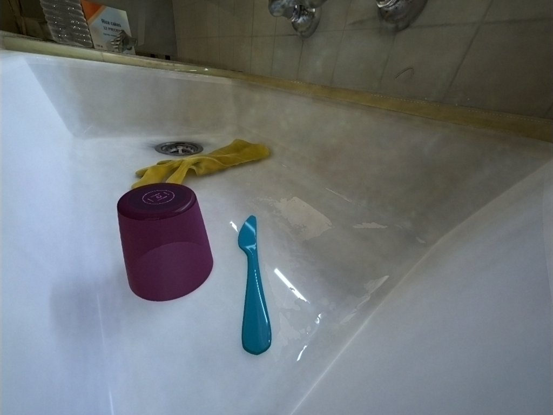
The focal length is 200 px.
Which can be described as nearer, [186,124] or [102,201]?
[102,201]

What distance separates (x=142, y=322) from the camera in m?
0.16

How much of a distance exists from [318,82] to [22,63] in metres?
0.54

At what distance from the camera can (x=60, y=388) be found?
10.9 cm

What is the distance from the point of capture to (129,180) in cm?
34.5

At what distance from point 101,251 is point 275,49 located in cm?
59.7

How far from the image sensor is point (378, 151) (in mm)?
359

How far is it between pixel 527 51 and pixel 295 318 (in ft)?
1.32

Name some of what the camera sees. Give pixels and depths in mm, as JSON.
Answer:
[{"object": "purple cup", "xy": [164, 255], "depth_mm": 159}, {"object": "blue plastic knife", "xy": [247, 241], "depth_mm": 249}, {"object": "water bottle", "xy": [67, 21], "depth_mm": 439}, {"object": "yellow glove", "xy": [219, 158], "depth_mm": 445}]

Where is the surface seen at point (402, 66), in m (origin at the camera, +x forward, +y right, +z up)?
(0.339, 0.208, 0.233)

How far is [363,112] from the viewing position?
381 mm

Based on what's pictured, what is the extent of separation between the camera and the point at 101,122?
50.2 centimetres

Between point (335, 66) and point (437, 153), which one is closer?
point (437, 153)

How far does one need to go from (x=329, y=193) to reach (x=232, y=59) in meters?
0.63

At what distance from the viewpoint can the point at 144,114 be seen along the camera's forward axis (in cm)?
54.4

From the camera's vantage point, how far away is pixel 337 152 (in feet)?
1.35

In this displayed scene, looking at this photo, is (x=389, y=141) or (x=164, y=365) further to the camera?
(x=389, y=141)

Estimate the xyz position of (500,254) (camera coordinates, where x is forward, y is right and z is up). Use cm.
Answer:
(9.1, 9.9, -2.1)
